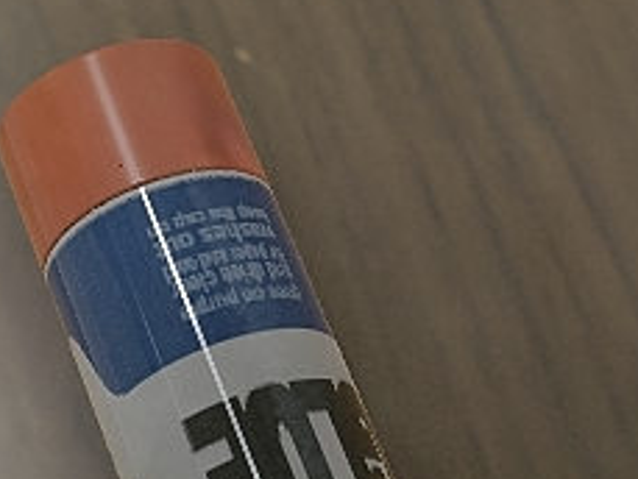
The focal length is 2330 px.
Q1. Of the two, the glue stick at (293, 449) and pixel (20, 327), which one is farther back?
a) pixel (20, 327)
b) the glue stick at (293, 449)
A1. a) pixel (20, 327)

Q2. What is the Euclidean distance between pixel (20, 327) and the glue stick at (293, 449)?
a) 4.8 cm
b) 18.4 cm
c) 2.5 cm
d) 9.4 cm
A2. a) 4.8 cm

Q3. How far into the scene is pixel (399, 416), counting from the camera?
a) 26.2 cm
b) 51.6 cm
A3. a) 26.2 cm

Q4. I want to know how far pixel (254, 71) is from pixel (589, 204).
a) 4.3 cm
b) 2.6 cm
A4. a) 4.3 cm

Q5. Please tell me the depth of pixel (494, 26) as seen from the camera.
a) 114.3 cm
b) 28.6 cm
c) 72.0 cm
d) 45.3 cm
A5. b) 28.6 cm

